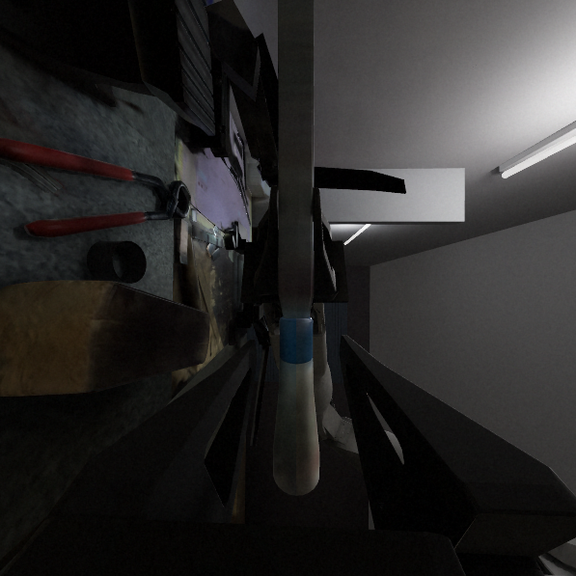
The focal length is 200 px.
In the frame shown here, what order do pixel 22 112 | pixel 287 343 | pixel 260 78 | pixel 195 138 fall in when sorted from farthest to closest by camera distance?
1. pixel 260 78
2. pixel 195 138
3. pixel 22 112
4. pixel 287 343

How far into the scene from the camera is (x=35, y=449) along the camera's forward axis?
0.475 ft

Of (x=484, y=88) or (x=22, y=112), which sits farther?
(x=484, y=88)

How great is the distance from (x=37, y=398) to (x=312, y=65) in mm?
285

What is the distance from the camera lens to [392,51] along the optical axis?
462 mm

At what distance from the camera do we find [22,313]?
0.371 ft

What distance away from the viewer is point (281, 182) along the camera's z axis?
4.35 inches

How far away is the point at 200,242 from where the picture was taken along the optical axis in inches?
17.71

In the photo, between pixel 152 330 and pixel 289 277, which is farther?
pixel 152 330

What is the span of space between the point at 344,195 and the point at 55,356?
101.9 cm

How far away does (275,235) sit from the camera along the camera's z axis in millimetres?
122

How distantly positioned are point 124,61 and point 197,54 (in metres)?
0.05

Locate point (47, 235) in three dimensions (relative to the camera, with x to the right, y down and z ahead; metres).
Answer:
(-0.172, -0.037, 0.140)

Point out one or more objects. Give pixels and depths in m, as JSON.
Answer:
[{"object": "grey frayed strand", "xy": [48, 180], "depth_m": 0.145}, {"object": "brown wooden block", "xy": [100, 337], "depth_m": 0.114}, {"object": "long flat metal bar", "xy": [296, 195], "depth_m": 0.110}, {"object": "black ring", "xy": [96, 254], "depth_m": 0.178}]

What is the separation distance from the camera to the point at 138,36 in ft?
0.40

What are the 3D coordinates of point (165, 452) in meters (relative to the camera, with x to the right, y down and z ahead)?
(-0.027, 0.036, 0.044)

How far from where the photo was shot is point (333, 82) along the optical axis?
1.744ft

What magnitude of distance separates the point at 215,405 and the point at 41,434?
0.20 m
